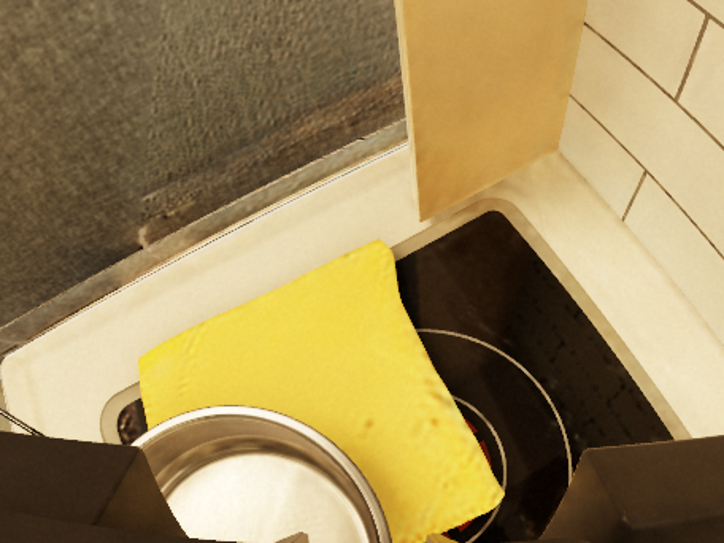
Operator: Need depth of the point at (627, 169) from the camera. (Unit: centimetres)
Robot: roughly 21.0 cm
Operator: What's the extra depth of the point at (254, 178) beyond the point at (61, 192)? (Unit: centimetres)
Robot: roughly 8.3 cm
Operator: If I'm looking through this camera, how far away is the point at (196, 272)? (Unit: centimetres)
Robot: roughly 24.3 cm
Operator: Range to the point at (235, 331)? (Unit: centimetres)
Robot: roughly 21.6 cm
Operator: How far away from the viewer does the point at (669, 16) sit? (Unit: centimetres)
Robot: roughly 14.9 cm
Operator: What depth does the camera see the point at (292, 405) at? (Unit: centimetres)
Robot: roughly 19.9 cm
